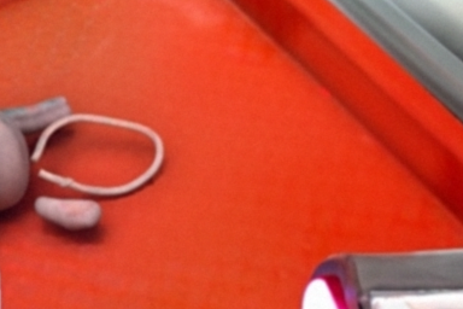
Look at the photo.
Question: How far left or right of the fingertips is pixel 403,122 in millimetres?
Answer: Right 79 mm

